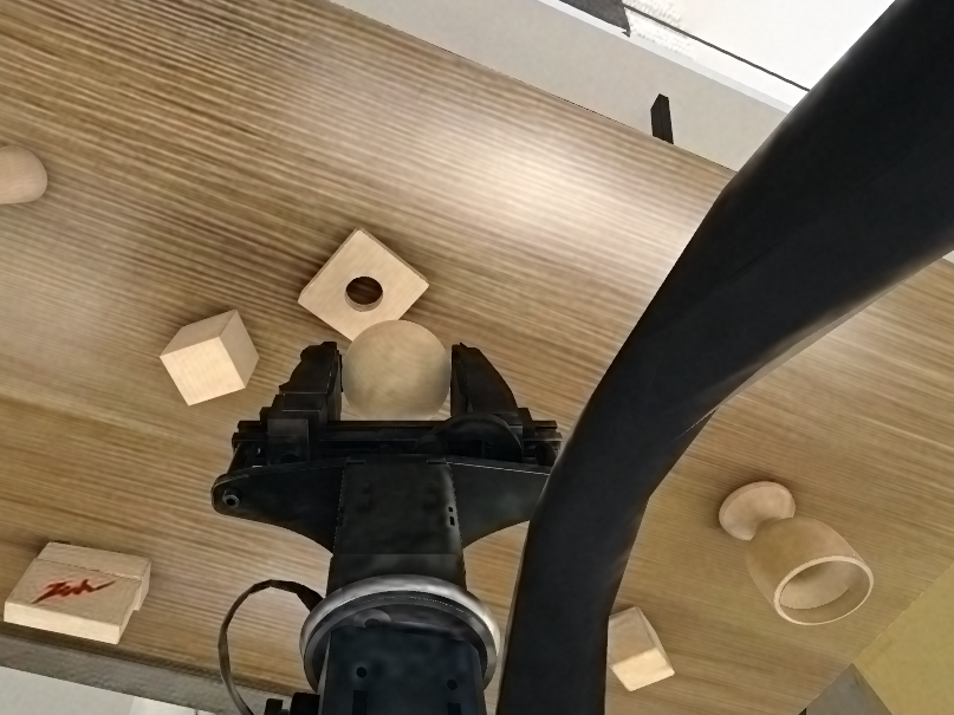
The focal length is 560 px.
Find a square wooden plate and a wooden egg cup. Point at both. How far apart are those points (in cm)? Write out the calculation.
Square wooden plate: pixel (400, 283), depth: about 26.2 cm
Wooden egg cup: pixel (835, 574), depth: about 28.8 cm
Difference in the image plane: about 27.0 cm
Depth difference = 28.8 - 26.2 = 2.6 cm
Distance = sqrt(difference in the image plane^2 + depth difference^2) = sqrt(27.0^2 + 2.6^2) = 27.1 cm
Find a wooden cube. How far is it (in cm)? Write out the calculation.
Position in the image: (203, 346)
Edge pixels: (171, 377), (250, 340)
Size in the image = sqrt((250 - 171)^2 + (377 - 340)^2) = 87 px
Real size: about 4.0 cm
Distance from the camera = focal length * real size / size in the image = 560 * 4.0 / 87 = 25.7 cm
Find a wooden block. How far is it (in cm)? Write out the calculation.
Position in the image: (90, 600)
Edge pixels: (14, 588), (131, 613)
Size in the image = sqrt((131 - 14)^2 + (613 - 588)^2) = 120 px
Real size: about 6.3 cm
Distance from the camera = focal length * real size / size in the image = 560 * 6.3 / 120 = 29.4 cm
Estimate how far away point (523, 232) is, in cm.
26.2
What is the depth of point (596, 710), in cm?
3.2
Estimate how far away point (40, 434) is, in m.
0.305
